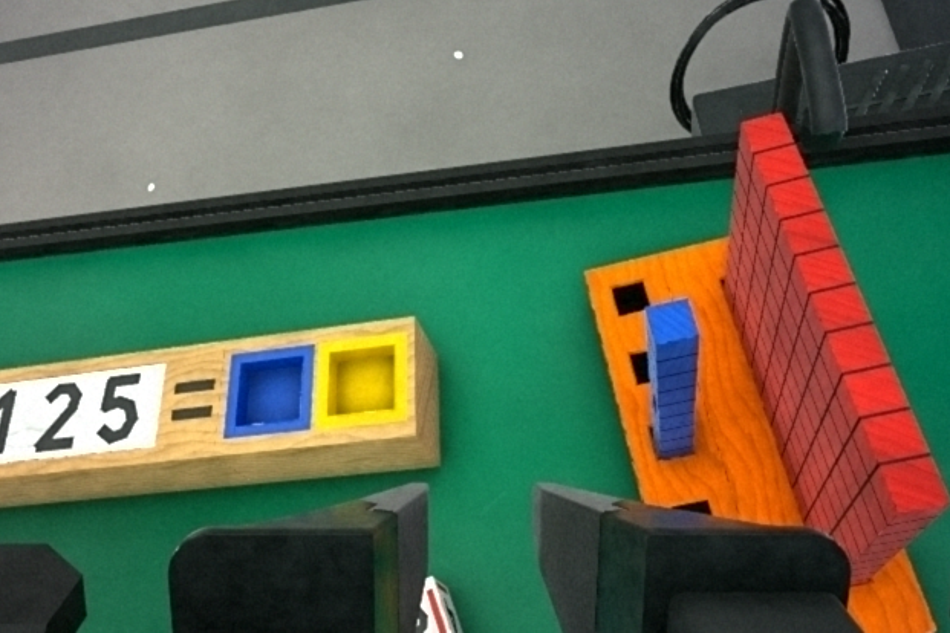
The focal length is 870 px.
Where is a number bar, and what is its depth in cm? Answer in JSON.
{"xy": [92, 410], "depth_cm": 43.6}
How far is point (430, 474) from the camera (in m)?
0.428
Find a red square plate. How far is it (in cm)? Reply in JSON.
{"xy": [832, 434], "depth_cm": 28.3}
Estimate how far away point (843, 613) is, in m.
0.117
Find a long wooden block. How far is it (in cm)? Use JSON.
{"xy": [329, 375], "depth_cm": 41.2}
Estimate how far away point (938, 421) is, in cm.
38.2
